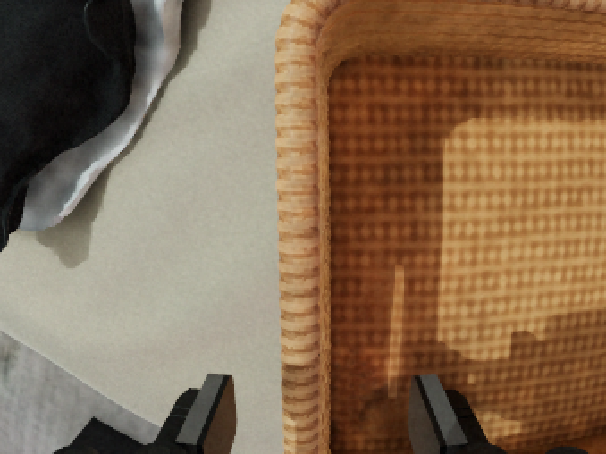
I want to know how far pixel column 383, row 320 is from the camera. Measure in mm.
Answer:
Looks like 288 mm.
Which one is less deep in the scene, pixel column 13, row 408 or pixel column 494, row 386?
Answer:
That's pixel column 494, row 386.
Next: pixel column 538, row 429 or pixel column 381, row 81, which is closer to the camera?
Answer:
Should be pixel column 381, row 81.
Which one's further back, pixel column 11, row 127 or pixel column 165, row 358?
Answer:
Pixel column 165, row 358 is the more distant one.
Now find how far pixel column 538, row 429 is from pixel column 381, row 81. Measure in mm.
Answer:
Approximately 269 mm.
